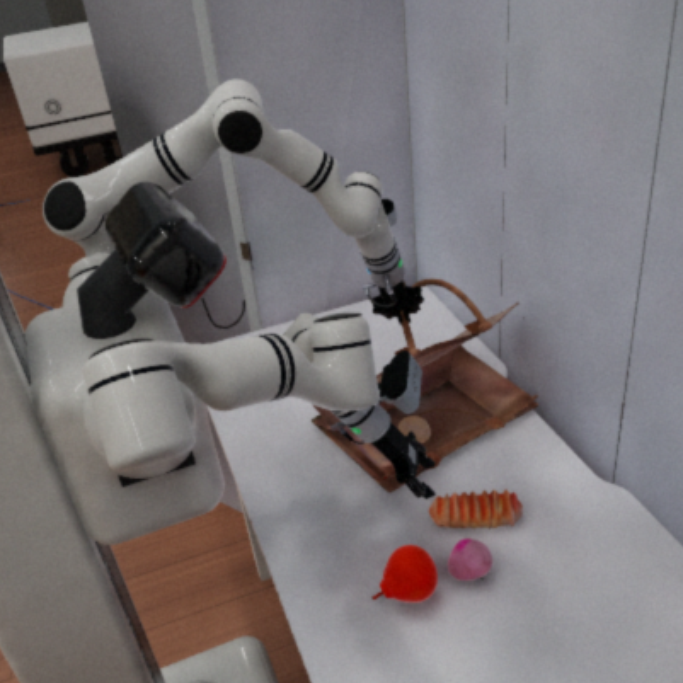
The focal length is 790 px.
From the viewpoint of this shot, is the red orange toy fruit located at 404,583 under 0.5 m away? Return JSON. -> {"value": false}
What is the range offset of the spot at pixel 309,615 behind the spot at pixel 46,600, in m? Return JSON. -> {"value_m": 0.174}
What's the z-distance of the pink toy fruit located at 476,559 from the camera, in m? Return JSON. -> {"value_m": 1.168}
Is it the spot at pixel 593,665 or the spot at pixel 329,232 that's farther from the camera? Return JSON. -> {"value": "spot at pixel 329,232"}
Is it the case that the spot at pixel 314,304 lies farther from the camera than the spot at pixel 28,595? Return JSON. -> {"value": true}
Work out how far the spot at pixel 111,77 is from the camera's viewpoint. (Unit: m) Return JSON. -> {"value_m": 1.751}
Can you measure the pink toy fruit located at 476,559 to the red orange toy fruit located at 404,583, in m? Return JSON. -> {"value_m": 0.118}
